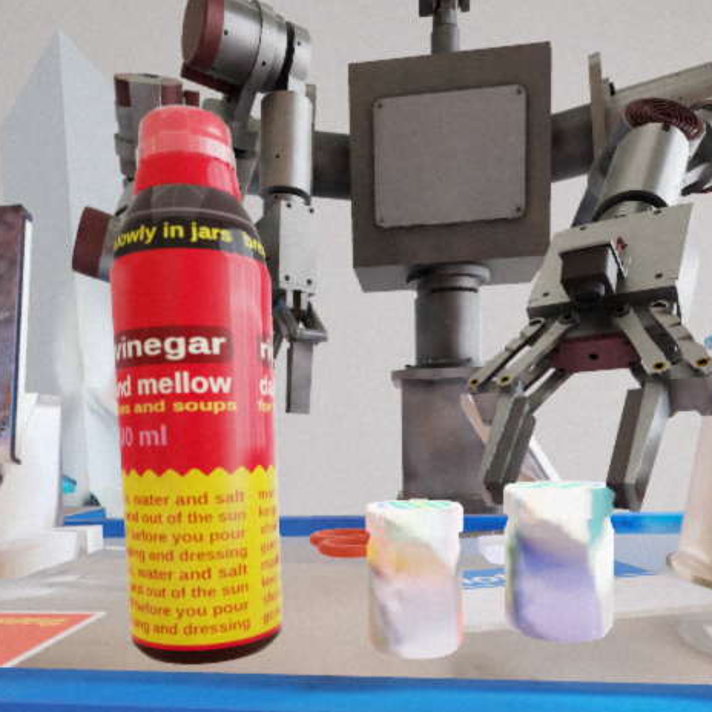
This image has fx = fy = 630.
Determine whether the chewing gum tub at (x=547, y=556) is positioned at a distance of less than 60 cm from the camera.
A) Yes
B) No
A)
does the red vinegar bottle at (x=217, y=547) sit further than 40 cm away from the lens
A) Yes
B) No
B)
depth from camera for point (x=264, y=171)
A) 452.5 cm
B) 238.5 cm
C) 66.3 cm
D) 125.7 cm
C)
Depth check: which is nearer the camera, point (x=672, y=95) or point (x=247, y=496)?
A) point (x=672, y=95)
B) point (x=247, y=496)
B)
